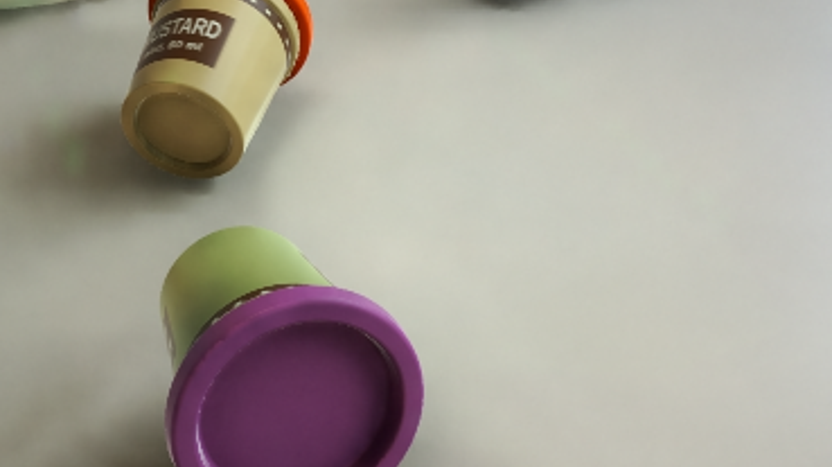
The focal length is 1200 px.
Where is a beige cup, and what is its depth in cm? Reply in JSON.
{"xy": [197, 113], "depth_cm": 34.0}
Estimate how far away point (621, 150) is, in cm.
34.5
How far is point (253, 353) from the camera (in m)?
0.231
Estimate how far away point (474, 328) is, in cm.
29.3
